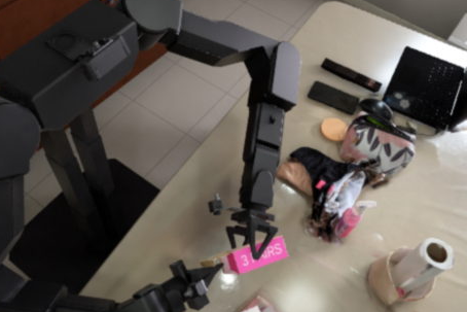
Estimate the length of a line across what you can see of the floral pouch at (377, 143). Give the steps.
True size: about 20.0 cm
Edge pixels: (346, 129), (411, 159)
Size in the image = sqrt((411 - 346)^2 + (159 - 129)^2) = 72 px
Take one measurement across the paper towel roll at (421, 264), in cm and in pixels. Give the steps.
True size: about 7.9 cm
Edge pixels: (413, 250), (429, 279)
Size in the image = sqrt((429 - 413)^2 + (279 - 250)^2) = 33 px
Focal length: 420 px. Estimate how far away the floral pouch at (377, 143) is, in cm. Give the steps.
Depth = focal length * true size / size in the image = 420 * 20.0 / 72 = 116.7 cm
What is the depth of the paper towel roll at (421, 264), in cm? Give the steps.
Depth = focal length * true size / size in the image = 420 * 7.9 / 33 = 100.5 cm
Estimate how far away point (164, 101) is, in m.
2.447
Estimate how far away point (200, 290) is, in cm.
78.2
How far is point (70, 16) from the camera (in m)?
0.819
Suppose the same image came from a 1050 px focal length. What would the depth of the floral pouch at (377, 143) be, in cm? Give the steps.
Depth = focal length * true size / size in the image = 1050 * 20.0 / 72 = 291.7 cm
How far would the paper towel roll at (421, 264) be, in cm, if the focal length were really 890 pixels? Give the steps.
Depth = focal length * true size / size in the image = 890 * 7.9 / 33 = 213.1 cm
